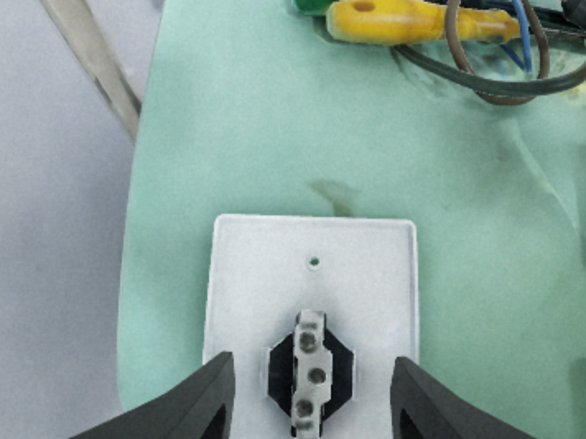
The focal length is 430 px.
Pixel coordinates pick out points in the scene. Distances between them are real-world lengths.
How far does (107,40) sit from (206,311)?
0.75 meters

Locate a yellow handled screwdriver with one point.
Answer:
[399, 22]

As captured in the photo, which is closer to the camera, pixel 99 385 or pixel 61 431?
pixel 61 431

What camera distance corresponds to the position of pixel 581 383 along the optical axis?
5.59 inches

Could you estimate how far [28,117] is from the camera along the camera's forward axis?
488 millimetres

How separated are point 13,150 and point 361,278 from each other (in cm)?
49.4

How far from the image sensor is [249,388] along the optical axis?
14.7cm

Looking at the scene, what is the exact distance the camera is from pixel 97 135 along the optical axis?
70.5 cm

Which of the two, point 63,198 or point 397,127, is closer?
point 397,127

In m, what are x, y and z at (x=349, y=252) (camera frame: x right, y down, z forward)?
(0.022, 0.013, 0.163)

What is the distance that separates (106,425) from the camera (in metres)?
0.06

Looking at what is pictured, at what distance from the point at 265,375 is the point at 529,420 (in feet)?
0.35

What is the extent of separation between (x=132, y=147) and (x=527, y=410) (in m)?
0.88

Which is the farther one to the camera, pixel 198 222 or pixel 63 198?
pixel 63 198

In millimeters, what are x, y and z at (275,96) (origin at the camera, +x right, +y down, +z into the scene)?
(-8, -56, 190)

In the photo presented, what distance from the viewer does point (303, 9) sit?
19.4 cm

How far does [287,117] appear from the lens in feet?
0.61

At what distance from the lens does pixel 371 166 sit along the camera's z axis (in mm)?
177
